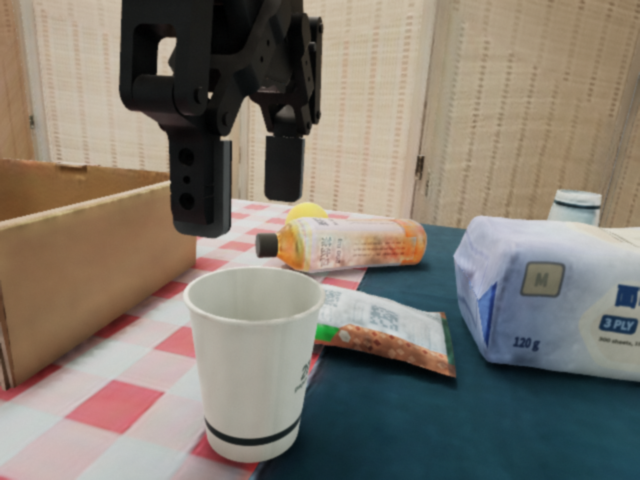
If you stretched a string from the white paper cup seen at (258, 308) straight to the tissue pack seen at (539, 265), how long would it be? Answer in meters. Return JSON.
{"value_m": 0.194}
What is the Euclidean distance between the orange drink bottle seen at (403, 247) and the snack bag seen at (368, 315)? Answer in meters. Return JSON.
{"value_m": 0.205}
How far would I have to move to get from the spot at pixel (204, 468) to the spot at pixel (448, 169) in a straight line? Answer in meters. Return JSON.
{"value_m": 0.728}
